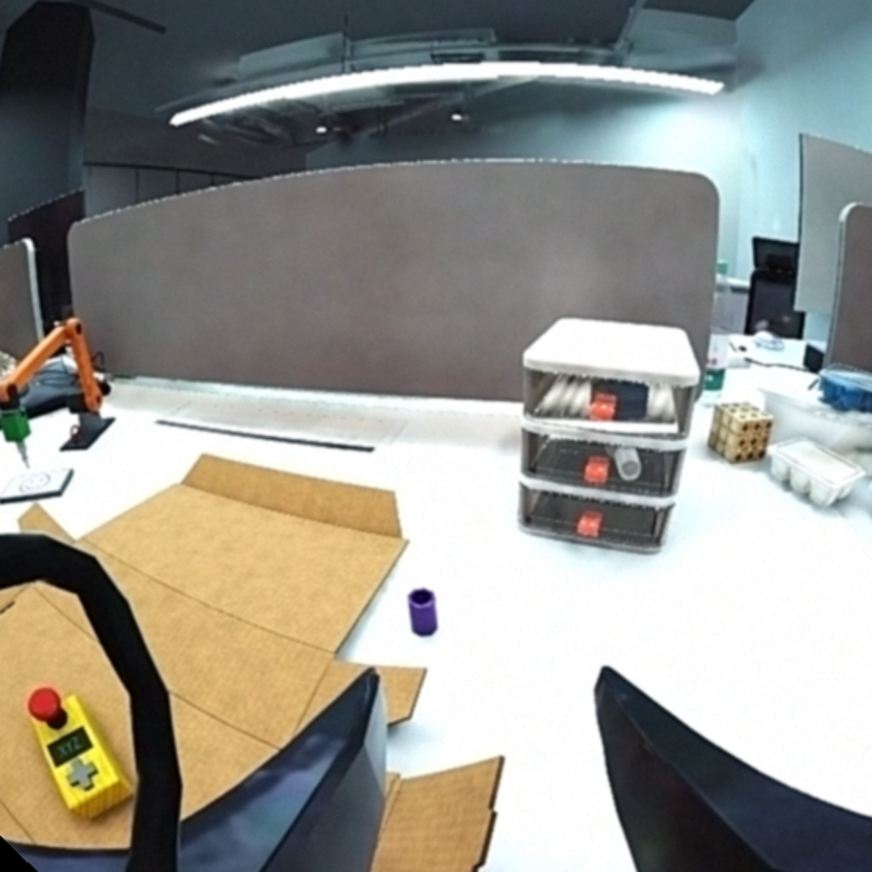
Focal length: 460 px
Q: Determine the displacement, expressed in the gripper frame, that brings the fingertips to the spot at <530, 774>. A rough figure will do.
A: Using the gripper's own axes, the move from the fingertips to the spot at <530, 774> is 2 cm to the right, 14 cm down and 8 cm forward.
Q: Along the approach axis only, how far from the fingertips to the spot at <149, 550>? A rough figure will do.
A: Looking down the gripper's axis, the fingertips are behind the spot at <149, 550> by 21 cm.
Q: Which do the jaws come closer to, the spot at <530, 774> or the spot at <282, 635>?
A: Among the spot at <530, 774> and the spot at <282, 635>, the end effector's fingertips are closer to the spot at <530, 774>.
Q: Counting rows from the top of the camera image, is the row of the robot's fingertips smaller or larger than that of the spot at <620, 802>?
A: The row number is smaller for the robot's fingertips.
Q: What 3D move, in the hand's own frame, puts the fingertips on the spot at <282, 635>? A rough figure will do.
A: Using the gripper's own axes, the move from the fingertips to the spot at <282, 635> is 13 cm to the left, 11 cm down and 15 cm forward.
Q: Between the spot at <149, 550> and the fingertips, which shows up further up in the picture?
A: The spot at <149, 550> is further up in the picture.
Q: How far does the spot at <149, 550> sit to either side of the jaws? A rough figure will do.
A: The arm's lateral step to align the jaws with the spot at <149, 550> is 28 cm to the left.
